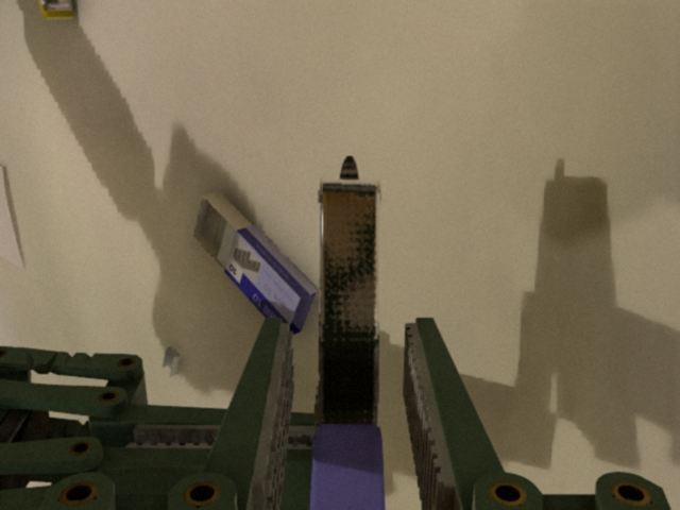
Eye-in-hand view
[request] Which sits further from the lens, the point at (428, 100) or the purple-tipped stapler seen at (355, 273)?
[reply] The point at (428, 100).
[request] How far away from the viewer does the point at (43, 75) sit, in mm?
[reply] 467mm.
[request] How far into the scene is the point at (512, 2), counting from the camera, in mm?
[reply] 215mm.
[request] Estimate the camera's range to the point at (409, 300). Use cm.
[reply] 28.1cm.
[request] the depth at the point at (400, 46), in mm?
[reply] 250mm.
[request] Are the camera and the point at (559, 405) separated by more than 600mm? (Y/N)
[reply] N.
